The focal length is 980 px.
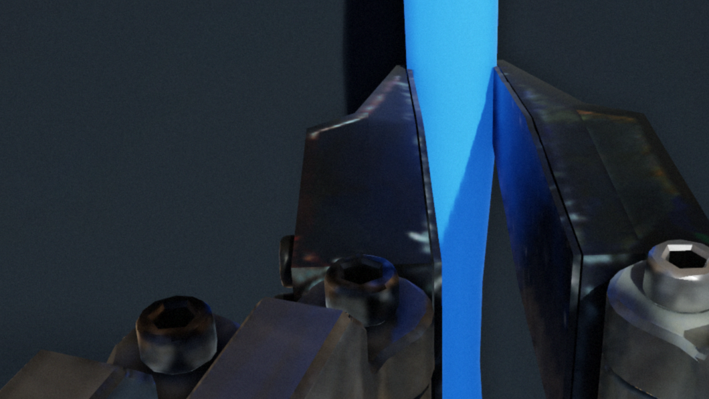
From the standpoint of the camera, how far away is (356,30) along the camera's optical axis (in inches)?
6.22

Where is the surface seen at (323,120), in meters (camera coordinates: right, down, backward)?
(-0.005, -0.013, -0.168)

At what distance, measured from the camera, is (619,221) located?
81 millimetres

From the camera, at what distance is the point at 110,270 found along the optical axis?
201mm

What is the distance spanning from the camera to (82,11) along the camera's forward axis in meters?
0.173

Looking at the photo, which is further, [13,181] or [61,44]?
[13,181]

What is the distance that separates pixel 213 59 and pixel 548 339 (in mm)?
97

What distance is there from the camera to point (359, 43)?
0.159 m

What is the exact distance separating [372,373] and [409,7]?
69 mm

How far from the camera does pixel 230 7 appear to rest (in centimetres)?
16.3

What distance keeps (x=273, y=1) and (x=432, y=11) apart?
0.046m

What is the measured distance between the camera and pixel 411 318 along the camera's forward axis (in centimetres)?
6.9

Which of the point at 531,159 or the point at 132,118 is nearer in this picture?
the point at 531,159

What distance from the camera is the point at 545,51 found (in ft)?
0.492

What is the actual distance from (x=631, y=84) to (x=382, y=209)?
0.251 feet

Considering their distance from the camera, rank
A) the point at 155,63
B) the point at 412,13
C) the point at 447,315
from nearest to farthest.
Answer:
the point at 412,13 < the point at 447,315 < the point at 155,63

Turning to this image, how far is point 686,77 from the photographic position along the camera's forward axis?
0.145m

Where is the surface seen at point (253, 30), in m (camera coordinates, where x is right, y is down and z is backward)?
(-0.017, -0.028, -0.164)

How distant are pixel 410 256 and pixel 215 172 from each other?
0.107 metres

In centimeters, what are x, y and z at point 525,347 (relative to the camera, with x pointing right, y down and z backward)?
(3.1, 2.7, -17.7)

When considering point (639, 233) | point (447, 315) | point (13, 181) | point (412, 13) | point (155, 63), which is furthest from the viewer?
point (13, 181)

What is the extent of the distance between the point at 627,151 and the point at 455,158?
3.8cm

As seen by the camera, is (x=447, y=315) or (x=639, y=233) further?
(x=447, y=315)
